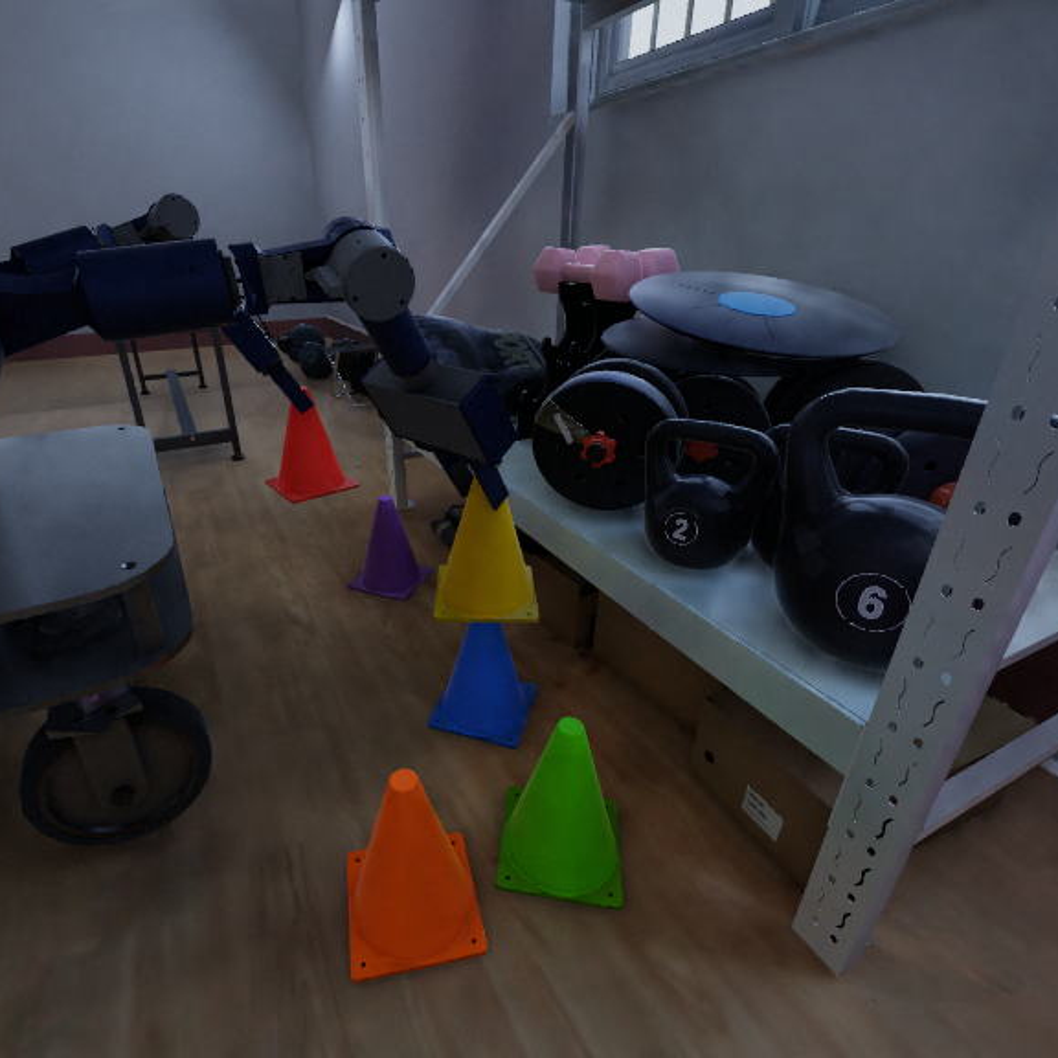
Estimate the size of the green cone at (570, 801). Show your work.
Physical span ≈ 19.0 cm
Edge pixels: (558, 899), (580, 721)
Span in the image = √((580 − 558)² + (899 − 721)²) = 179 px
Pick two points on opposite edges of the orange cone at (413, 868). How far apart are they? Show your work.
Physical span ≈ 12.7 cm
Edge pixels: (347, 883), (466, 857)
Span in the image = √((466 − 347)² + (883 − 857)²) = 122 px
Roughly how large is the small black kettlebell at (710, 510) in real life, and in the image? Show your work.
Physical span ≈ 16.5 cm
Edge pixels: (709, 569), (713, 422)
Span in the image = √((713 − 709)² + (569 − 422)²) = 147 px
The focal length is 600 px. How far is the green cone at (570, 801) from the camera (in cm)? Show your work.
Distance = focal length × physical span / span in the image = 600 × 19.0 / 179 = 63.7 cm
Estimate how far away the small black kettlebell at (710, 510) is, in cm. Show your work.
Distance = focal length × physical span / span in the image = 600 × 16.5 / 147 = 67.3 cm
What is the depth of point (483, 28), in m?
1.704
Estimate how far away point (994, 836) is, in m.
0.664
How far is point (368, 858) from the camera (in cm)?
56.5
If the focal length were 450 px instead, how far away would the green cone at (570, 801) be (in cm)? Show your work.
Distance = focal length × physical span / span in the image = 450 × 19.0 / 179 = 47.8 cm
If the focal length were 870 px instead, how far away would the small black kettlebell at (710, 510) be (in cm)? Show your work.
Distance = focal length × physical span / span in the image = 870 × 16.5 / 147 = 97.7 cm
